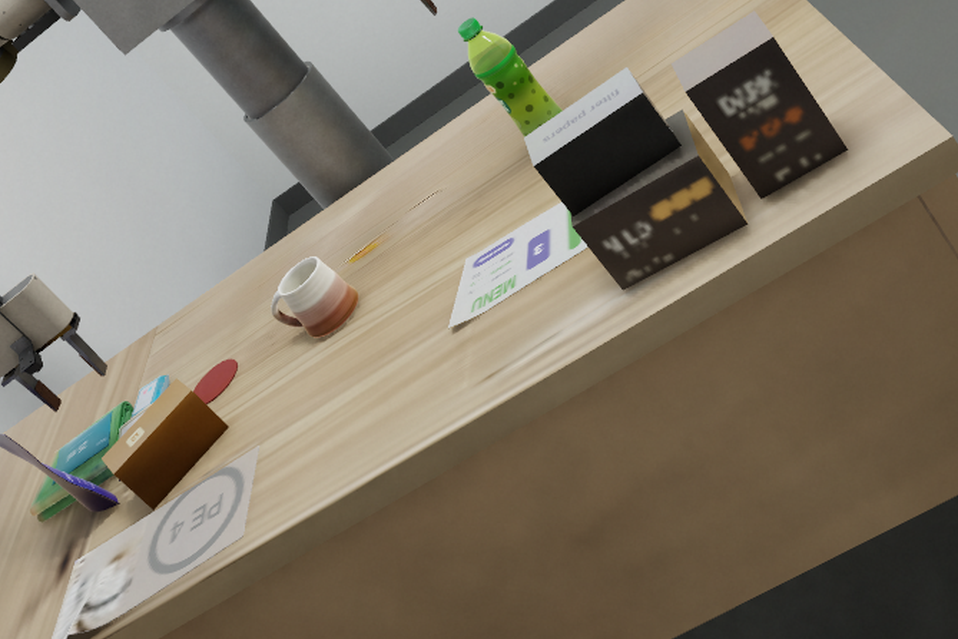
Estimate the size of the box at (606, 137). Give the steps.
Physical span ≈ 13.3 cm
Opposite edges: (544, 179), (654, 106)
Apparent span = √((654 − 544)² + (179 − 106)²) = 132 px
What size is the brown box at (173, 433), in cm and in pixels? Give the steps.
Physical span ≈ 14.8 cm
Opposite edges: (126, 485), (203, 401)
Apparent span = √((203 − 126)² + (485 − 401)²) = 114 px
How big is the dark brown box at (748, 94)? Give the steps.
Physical span ≈ 16.7 cm
Opposite edges: (711, 38), (803, 175)
Apparent span = √((803 − 711)² + (175 − 38)²) = 165 px
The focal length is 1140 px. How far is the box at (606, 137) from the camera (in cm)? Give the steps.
Distance = focal length × physical span ÷ apparent span = 1140 × 13.3 ÷ 132 = 114.9 cm
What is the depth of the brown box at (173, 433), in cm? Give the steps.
Distance = focal length × physical span ÷ apparent span = 1140 × 14.8 ÷ 114 = 148.0 cm
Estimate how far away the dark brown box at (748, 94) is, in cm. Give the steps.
Distance = focal length × physical span ÷ apparent span = 1140 × 16.7 ÷ 165 = 115.4 cm
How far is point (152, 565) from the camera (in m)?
1.425
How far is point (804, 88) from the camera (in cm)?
111.3
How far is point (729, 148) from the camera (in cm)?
114.8
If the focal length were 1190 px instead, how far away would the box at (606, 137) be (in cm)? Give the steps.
Distance = focal length × physical span ÷ apparent span = 1190 × 13.3 ÷ 132 = 119.9 cm
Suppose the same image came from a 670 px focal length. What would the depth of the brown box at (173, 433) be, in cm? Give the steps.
Distance = focal length × physical span ÷ apparent span = 670 × 14.8 ÷ 114 = 87.0 cm
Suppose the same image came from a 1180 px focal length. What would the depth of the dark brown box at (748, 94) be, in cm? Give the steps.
Distance = focal length × physical span ÷ apparent span = 1180 × 16.7 ÷ 165 = 119.4 cm
